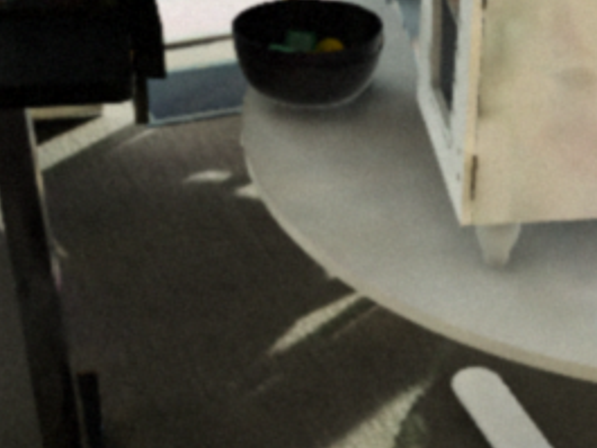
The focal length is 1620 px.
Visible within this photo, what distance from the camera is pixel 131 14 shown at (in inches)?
67.63

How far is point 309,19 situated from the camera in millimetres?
1886

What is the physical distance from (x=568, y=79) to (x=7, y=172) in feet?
2.415

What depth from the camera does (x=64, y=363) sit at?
2026 millimetres

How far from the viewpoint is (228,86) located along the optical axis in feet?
11.295

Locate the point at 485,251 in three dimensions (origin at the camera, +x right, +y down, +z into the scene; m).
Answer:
(0.177, 0.026, 1.530)

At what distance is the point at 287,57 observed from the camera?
1.740 metres

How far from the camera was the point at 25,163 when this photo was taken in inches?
73.64

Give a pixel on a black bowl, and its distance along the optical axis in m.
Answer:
[368,25], 1.848 m

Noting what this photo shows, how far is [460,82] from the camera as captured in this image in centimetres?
143.4

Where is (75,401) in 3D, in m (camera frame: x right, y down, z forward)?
(-0.274, 0.219, 2.060)

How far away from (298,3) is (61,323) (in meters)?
0.482

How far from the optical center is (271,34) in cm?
187.7

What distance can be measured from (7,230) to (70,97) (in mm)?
396
